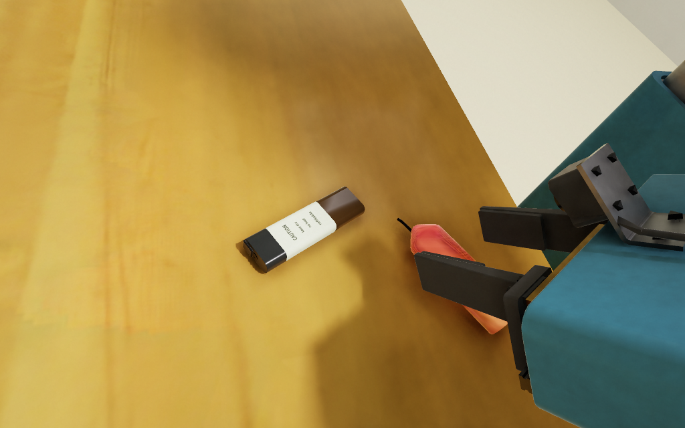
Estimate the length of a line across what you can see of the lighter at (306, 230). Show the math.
Real size ≈ 2.4 cm
Opposite edges: (295, 212), (314, 244)
Size in pixels = √((314 − 295)² + (244 − 212)²) = 37 px
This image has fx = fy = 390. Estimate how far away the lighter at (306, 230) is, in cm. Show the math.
Depth = focal length × real size / size in pixels = 390 × 2.4 / 37 = 25.3 cm
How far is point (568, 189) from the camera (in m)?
0.166
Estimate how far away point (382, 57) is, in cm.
40.8
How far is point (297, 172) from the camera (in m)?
0.291
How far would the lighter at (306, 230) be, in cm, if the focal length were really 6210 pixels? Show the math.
Depth = focal length × real size / size in pixels = 6210 × 2.4 / 37 = 402.8 cm
